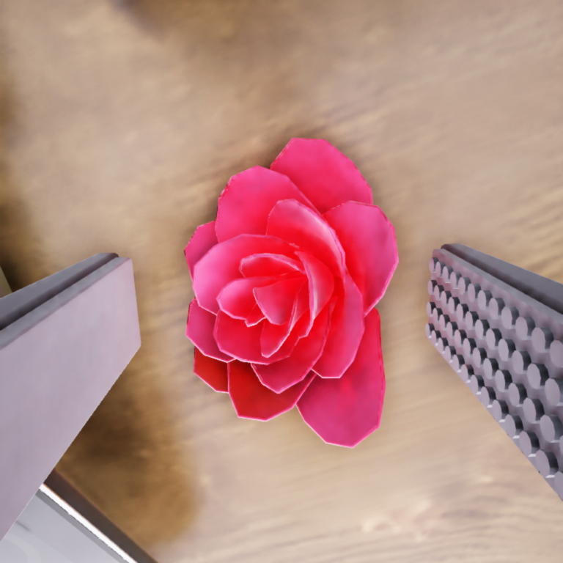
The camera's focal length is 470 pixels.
Q: Looking through the wrist camera, do I go up or down to face the spot at (129, 96) head-on?
A: Up.
Q: Which way should you move, and how far in each direction, so you point directly at the spot at (60, 14)? No need to be exact.
A: 5 centimeters to the left, then 6 centimeters up.
Q: Measured only along the gripper's pointing direction, how far away from the fingertips is the spot at (129, 96)? No need to be exact.
A: Approximately 1 centimeter.
Q: Is the spot at (212, 557) leftwards compared to the claw?
A: Yes.
Q: How far left/right must the TCP travel to sit in line with the spot at (129, 96)? No need to be exact.
A: 3 centimeters to the left.
Q: vertical offset of the spot at (212, 557) from the tool axis in the end effector's frame? No need to be exact.
A: 9 centimeters down.
Q: How far forward of the tool tip is the spot at (60, 14), along the tool axis? No need to be exact.
A: Approximately 1 centimeter.
